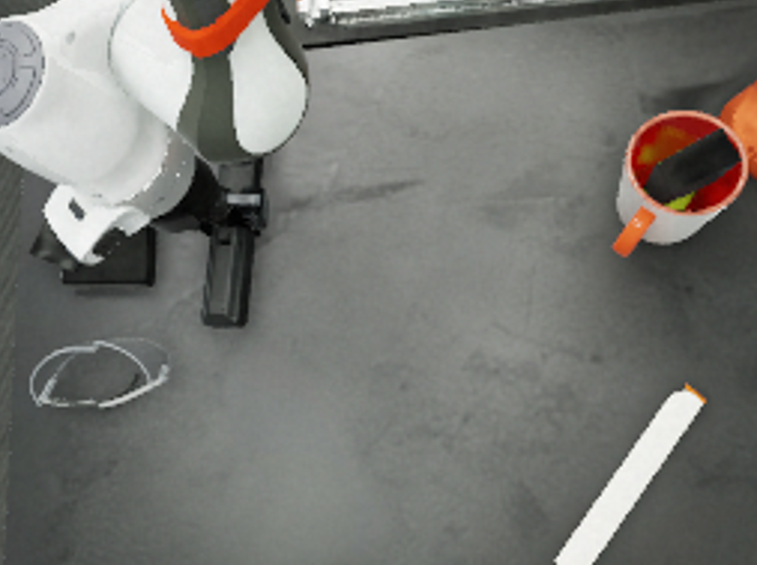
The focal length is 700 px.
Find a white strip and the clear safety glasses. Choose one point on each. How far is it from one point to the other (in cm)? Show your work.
White strip: at (611, 515), depth ≈ 60.4 cm
Clear safety glasses: at (43, 375), depth ≈ 73.4 cm
Offset in the image plane ≈ 56.0 cm
Depth offset = 73.4 − 60.4 = 13.0 cm
Total distance = √(offset in the image plane² + depth offset²) = √(56.0² + 13.0²) = 57.5 cm
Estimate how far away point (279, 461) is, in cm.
68.0
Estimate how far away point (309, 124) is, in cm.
78.4
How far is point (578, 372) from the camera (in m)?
0.65
